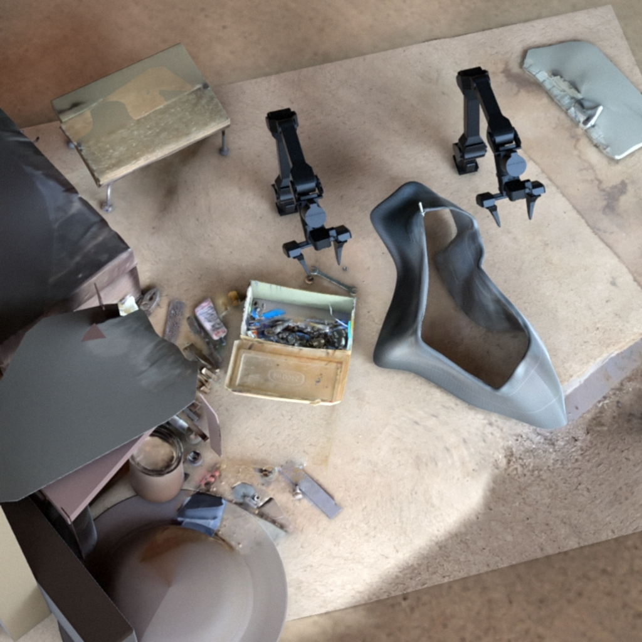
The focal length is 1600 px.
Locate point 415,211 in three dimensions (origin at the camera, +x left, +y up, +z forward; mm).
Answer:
(-265, 307, 4492)

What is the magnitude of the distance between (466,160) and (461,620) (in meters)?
1.35

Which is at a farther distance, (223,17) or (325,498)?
(223,17)

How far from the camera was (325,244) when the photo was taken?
4311 mm

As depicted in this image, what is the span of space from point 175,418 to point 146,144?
0.80 m

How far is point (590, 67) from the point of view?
16.449ft

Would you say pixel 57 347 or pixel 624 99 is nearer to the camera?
pixel 57 347

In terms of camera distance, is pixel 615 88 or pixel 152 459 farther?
pixel 615 88

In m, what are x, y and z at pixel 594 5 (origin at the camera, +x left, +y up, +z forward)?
(-0.877, 1.014, 5.138)

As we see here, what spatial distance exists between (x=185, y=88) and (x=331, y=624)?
1.60 m

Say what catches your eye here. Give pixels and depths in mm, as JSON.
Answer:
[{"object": "blue black scrap", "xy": [193, 510], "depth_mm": 4357}, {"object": "low tan wooden stool", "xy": [187, 117], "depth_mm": 4638}, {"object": "parts box", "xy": [271, 377], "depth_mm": 4420}, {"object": "pale gray sheet", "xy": [619, 126], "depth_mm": 4923}]

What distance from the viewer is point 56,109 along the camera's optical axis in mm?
4640

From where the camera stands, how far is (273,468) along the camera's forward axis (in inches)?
174.05

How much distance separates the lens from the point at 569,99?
16.276 ft

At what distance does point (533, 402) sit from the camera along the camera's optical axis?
14.265 feet

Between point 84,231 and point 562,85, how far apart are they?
1.59 meters

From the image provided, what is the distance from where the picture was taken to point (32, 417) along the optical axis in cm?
404.2

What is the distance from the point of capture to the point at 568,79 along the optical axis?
498.8cm
